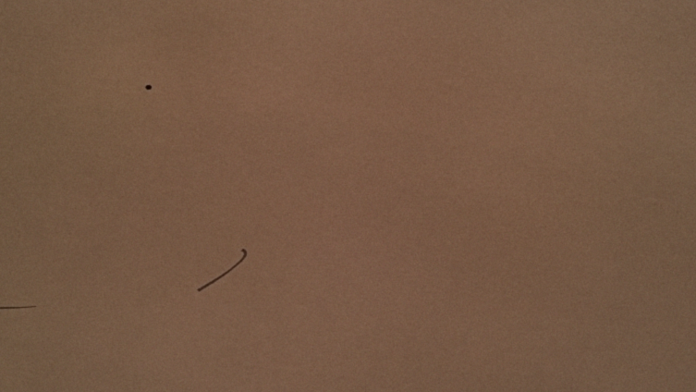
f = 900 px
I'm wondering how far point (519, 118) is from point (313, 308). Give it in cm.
10.8 centimeters
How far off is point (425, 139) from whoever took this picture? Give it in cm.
30.1 centimeters
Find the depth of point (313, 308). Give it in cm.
24.7 centimeters
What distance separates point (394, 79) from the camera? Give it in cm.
32.6 centimeters
